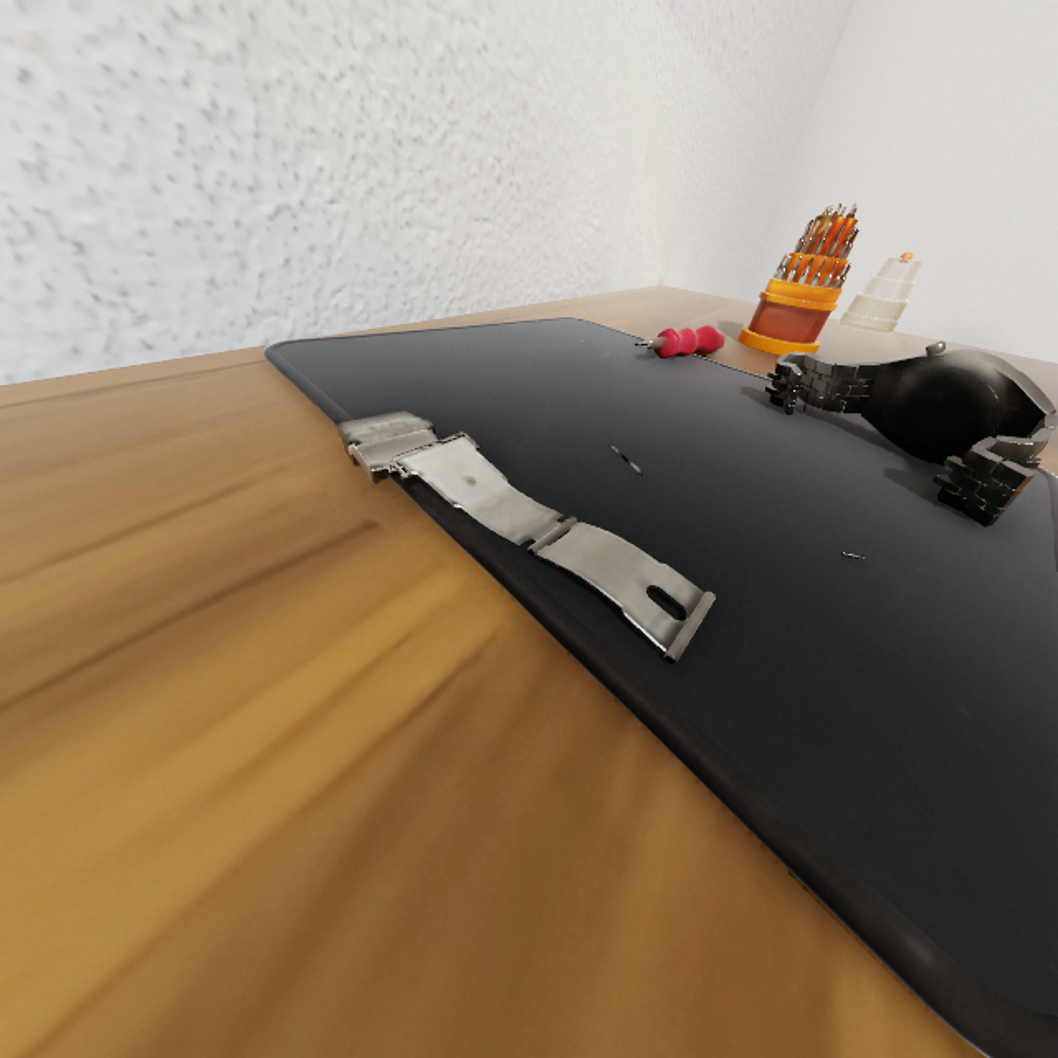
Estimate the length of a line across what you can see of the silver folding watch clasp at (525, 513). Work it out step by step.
Real span ≈ 7.8 cm
Opposite edges: (425, 444), (695, 631)
Span in the image = sqrt((695 - 425)^2 + (631 - 444)^2) = 328 px
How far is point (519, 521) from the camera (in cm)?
8.8
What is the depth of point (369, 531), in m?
0.088
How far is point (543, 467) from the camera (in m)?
0.112
